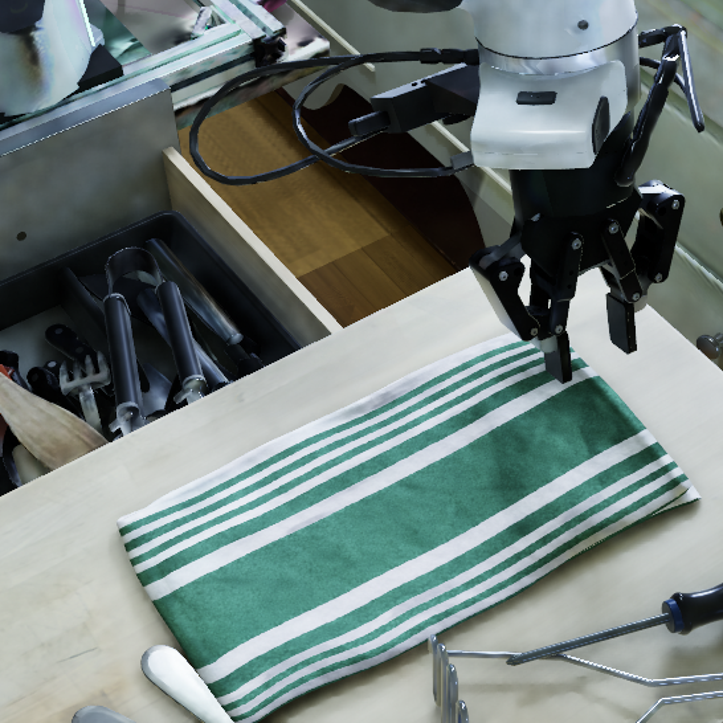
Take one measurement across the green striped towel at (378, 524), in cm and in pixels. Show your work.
Real size: about 31.9 cm
Edge pixels: (172, 631), (622, 400)
Apparent size = sqrt((622 - 172)^2 + (631 - 400)^2) = 506 px
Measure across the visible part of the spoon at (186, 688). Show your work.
Real size: about 1.9 cm
Edge pixels: (174, 701), (199, 676)
Apparent size = sqrt((199 - 174)^2 + (701 - 676)^2) = 35 px
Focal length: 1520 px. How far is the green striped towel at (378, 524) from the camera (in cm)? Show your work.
Depth = focal length * real size / apparent size = 1520 * 31.9 / 506 = 95.8 cm
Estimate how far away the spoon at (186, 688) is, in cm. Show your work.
Depth = focal length * real size / apparent size = 1520 * 1.9 / 35 = 82.5 cm
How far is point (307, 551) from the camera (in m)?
0.905
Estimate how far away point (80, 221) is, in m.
1.332
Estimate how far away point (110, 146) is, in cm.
130.3
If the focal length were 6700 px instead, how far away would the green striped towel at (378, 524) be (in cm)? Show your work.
Depth = focal length * real size / apparent size = 6700 * 31.9 / 506 = 422.4 cm
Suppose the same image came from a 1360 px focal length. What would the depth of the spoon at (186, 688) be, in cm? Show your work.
Depth = focal length * real size / apparent size = 1360 * 1.9 / 35 = 73.8 cm
